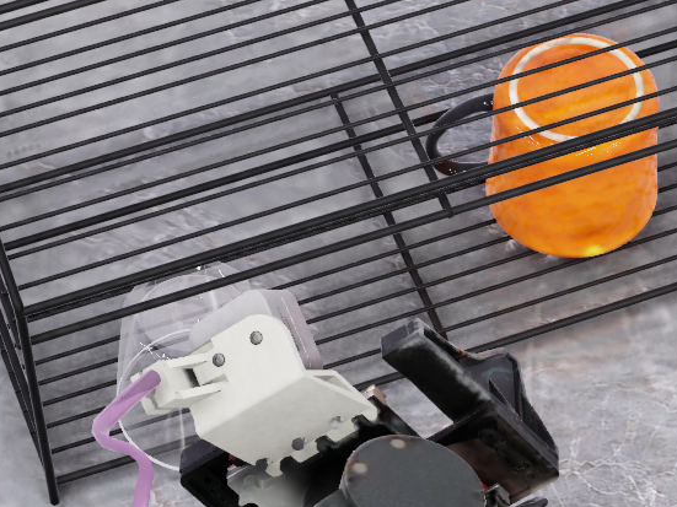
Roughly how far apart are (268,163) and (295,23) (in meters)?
0.147

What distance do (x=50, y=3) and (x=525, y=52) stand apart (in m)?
0.306

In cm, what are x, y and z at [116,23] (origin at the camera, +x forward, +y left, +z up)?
(176.0, 12.4, 12.8)

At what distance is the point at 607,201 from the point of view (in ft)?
5.258

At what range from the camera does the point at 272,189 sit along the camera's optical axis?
1690 millimetres

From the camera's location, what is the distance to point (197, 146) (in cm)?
170.8

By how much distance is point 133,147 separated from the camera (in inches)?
66.44

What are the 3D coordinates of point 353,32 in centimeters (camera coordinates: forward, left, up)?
(156.5, -0.7, 11.0)

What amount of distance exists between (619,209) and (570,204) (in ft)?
0.095

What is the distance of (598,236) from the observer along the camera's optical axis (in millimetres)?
1623

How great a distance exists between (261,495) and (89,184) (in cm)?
39.6

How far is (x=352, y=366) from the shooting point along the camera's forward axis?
1623 millimetres

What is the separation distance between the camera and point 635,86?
159.2 centimetres

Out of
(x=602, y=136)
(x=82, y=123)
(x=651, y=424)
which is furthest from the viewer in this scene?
(x=82, y=123)

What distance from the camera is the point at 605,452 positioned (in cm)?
158.9

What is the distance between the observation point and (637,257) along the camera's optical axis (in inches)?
65.27

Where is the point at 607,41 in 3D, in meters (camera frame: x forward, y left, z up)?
(1.611, -0.137, 0.109)

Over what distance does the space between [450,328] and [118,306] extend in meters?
0.176

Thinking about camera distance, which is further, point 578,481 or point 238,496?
point 578,481

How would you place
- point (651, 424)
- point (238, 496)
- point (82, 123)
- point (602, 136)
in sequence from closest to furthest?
point (238, 496), point (602, 136), point (651, 424), point (82, 123)

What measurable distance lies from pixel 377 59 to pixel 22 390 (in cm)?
24.0

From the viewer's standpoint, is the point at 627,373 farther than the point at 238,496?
Yes

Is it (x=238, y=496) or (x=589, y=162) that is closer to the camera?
(x=238, y=496)
